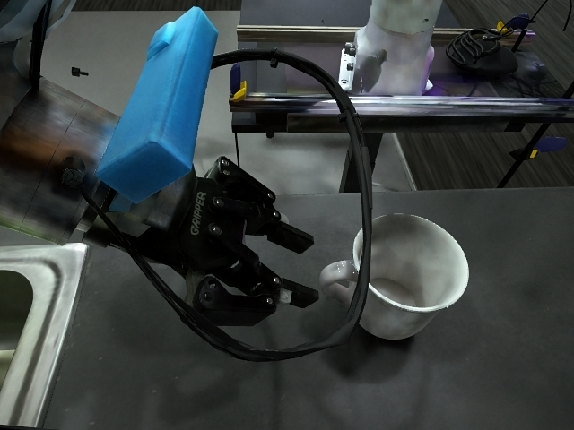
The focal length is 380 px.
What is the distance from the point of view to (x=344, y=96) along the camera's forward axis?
244 mm

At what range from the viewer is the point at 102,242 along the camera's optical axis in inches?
9.05

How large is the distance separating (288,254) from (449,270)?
0.549 ft

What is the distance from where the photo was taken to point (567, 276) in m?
0.412

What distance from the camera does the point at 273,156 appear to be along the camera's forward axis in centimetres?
176.9

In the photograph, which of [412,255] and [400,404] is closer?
[400,404]

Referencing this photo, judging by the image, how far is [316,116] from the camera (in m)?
0.685

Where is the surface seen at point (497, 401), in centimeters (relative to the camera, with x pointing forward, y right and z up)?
(33.1, 18.2, -16.2)

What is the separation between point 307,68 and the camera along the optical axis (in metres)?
0.257

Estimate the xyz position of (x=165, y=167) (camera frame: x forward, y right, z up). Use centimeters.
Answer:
(15.7, -5.0, 2.0)

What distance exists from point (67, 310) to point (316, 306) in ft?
0.791

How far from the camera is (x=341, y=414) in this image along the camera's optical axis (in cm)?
32.1

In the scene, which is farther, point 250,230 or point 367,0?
point 367,0

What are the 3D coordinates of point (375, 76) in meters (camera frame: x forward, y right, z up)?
(0.682, 0.158, 0.248)

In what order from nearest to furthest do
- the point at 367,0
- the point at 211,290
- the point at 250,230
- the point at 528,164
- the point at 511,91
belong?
the point at 211,290 → the point at 250,230 → the point at 511,91 → the point at 367,0 → the point at 528,164

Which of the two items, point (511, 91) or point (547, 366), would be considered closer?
point (547, 366)

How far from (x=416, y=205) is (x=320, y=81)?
0.266m

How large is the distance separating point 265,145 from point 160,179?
1.681 m

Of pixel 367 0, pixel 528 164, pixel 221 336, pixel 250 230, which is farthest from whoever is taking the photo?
pixel 528 164

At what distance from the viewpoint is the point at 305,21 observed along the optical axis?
3.193 feet

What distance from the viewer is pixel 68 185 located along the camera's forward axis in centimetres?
18.8

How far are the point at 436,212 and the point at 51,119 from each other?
0.405 meters

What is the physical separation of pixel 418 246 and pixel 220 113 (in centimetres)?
176.3
